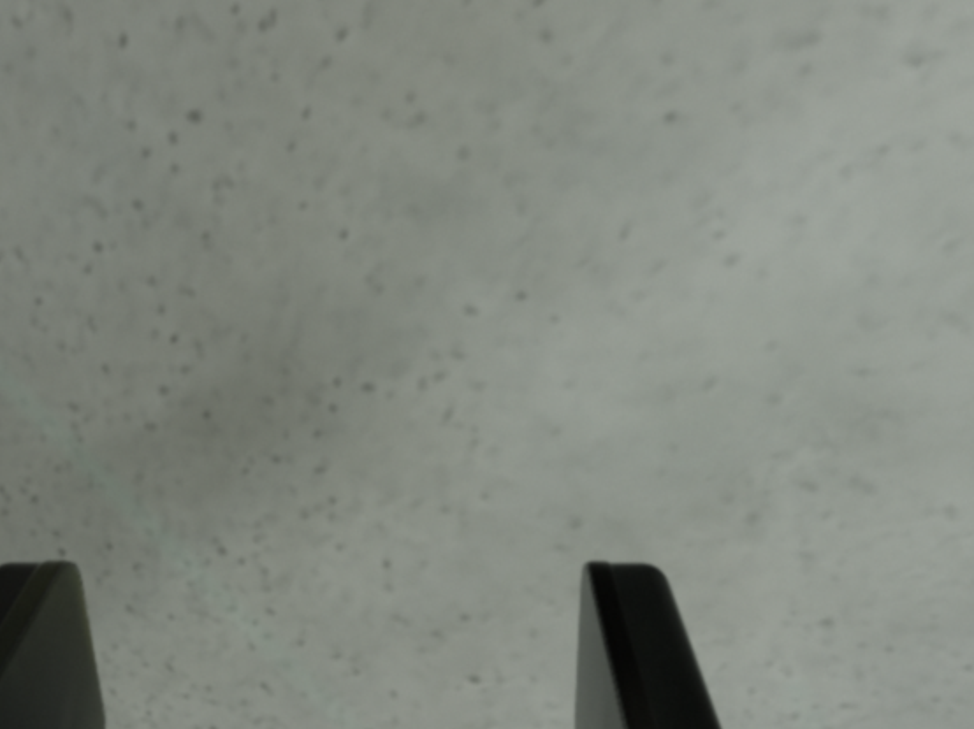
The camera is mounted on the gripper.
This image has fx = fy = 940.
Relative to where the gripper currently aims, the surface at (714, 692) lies 6.5 cm to the right and 8.4 cm down.
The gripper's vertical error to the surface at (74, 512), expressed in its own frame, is 6.2 cm down.
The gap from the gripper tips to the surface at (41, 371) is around 14.1 cm.
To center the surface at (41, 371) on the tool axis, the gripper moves 7.5 cm to the left and 2.8 cm down.
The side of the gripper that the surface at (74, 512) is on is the left.
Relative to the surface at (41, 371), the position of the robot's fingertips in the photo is lower.
